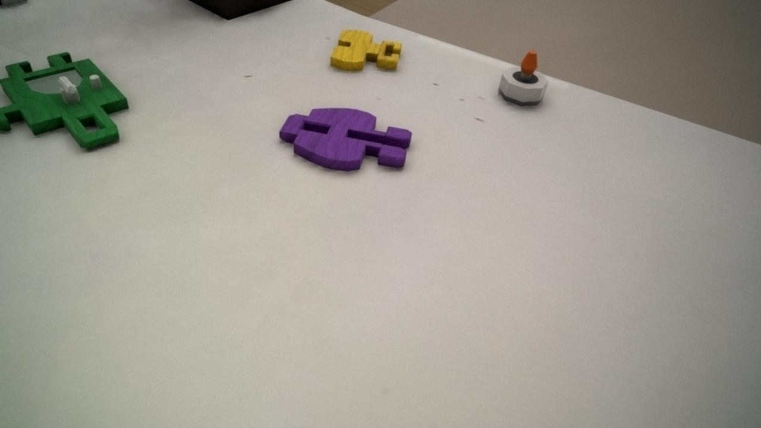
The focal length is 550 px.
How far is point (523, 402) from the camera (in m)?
0.20
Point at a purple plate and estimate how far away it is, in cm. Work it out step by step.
Position in the image: (331, 129)
Opposite edges: (278, 132), (409, 146)
Apparent size = sqrt((409 - 278)**2 + (146 - 132)**2) = 132 px
Real size ~ 7.2 cm
Distance = focal length * real size / apparent size = 550 * 7.2 / 132 = 30.0 cm
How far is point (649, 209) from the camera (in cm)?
29.0
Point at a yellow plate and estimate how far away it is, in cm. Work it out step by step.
Position in the image: (354, 40)
Opposite edges: (335, 46), (398, 61)
Apparent size = sqrt((398 - 335)**2 + (61 - 46)**2) = 65 px
Real size ~ 4.6 cm
Distance = focal length * real size / apparent size = 550 * 4.6 / 65 = 38.9 cm
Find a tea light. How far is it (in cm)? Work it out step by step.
Position in the image: (534, 84)
Opposite edges: (513, 67), (540, 101)
Apparent size = sqrt((540 - 513)**2 + (101 - 67)**2) = 43 px
Real size ~ 3.0 cm
Distance = focal length * real size / apparent size = 550 * 3.0 / 43 = 38.4 cm
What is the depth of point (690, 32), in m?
0.49
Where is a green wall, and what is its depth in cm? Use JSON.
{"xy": [65, 91], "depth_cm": 29.6}
